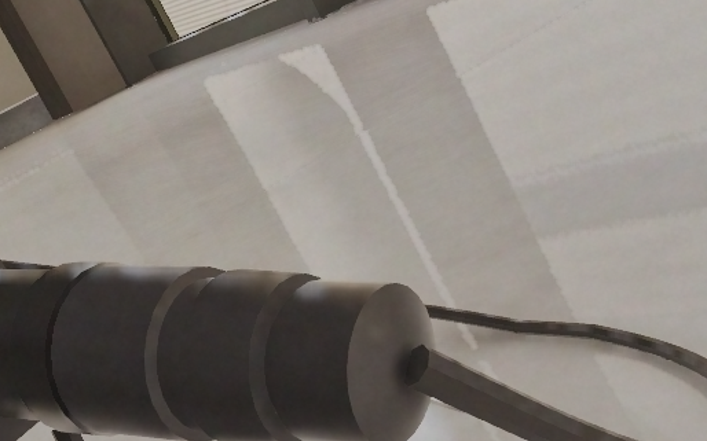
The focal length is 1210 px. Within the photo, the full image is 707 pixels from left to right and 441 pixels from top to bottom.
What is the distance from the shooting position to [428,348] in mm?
116

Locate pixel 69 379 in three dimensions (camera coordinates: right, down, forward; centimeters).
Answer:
(-3.0, 1.7, 13.1)

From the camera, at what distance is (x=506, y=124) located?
661mm

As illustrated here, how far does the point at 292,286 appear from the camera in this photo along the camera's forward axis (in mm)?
123

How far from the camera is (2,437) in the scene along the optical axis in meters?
0.149

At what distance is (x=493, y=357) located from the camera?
0.359 m

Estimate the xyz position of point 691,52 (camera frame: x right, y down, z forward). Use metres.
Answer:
(0.170, -0.084, 0.610)

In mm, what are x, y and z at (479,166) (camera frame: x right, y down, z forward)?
(62, -26, 599)

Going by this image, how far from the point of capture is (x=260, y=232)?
707 millimetres

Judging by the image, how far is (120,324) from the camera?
127 mm

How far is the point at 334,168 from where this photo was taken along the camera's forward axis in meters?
0.787

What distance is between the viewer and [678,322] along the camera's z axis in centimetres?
31.9
